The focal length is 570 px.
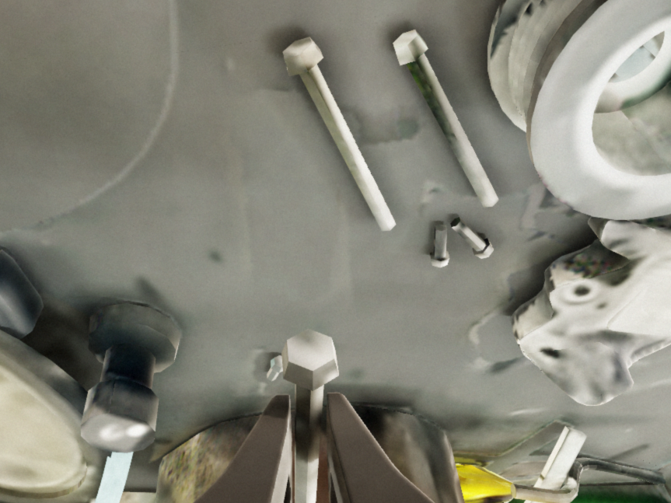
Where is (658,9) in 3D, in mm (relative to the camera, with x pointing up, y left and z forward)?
(42, -56, 104)

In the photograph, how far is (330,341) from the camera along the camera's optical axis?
9.1cm

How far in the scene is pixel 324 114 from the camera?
145 mm

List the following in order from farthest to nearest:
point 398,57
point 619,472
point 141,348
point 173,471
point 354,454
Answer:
point 619,472, point 173,471, point 141,348, point 398,57, point 354,454

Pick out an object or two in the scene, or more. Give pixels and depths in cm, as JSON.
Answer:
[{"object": "silver bolt", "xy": [305, 357], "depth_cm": 8.9}, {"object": "white stick", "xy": [565, 442], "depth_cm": 25.2}, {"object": "light grey metal component", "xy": [656, 306], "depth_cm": 17.8}]

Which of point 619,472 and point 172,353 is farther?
point 619,472

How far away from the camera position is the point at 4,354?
17.3cm

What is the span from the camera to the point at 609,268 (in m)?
0.173

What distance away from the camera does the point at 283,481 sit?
0.085 m

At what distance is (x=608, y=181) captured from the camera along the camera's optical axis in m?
0.127

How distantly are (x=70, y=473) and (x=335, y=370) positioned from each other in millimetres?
179

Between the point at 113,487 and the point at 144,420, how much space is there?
0.180 feet

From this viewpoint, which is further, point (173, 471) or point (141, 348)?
point (173, 471)

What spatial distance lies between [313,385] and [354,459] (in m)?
0.014

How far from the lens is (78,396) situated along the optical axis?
0.602 feet

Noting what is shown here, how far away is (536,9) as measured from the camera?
0.413ft

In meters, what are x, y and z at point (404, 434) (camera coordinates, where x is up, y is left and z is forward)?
(-0.077, -0.029, 0.239)

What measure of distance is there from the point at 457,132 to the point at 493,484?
17.5cm
